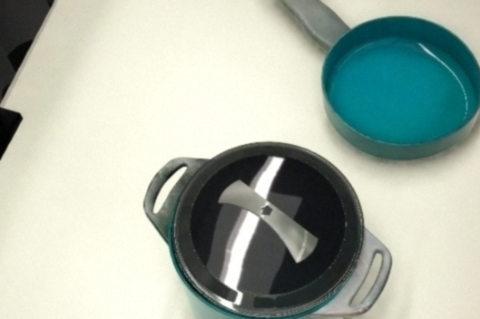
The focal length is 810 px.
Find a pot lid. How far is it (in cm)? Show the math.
Pixel: (237, 229)
Edges: (171, 229), (364, 229)
Size in pixels = 364 − 171 = 193 px
Real size ≈ 11.1 cm
Depth = focal length × real size / size in pixels = 810 × 11.1 / 193 = 46.6 cm
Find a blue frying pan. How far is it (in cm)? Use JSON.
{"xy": [386, 90], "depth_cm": 60.8}
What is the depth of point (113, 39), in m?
0.645
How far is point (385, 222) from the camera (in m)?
0.561
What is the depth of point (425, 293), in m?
0.537
